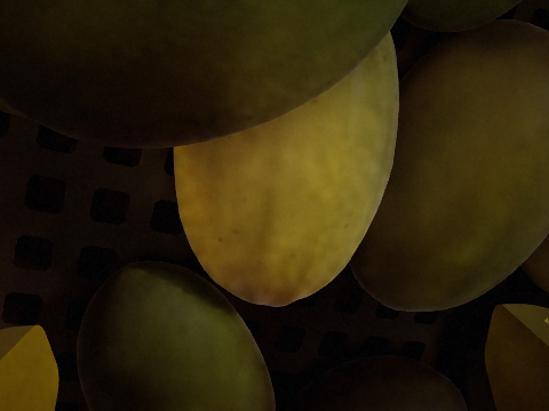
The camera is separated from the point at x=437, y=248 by 6.1 inches.
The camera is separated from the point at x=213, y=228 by 5.4 inches.
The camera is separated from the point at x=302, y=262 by 5.3 inches.
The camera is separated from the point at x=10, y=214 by 6.3 inches.
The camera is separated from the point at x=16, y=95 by 3.2 inches.
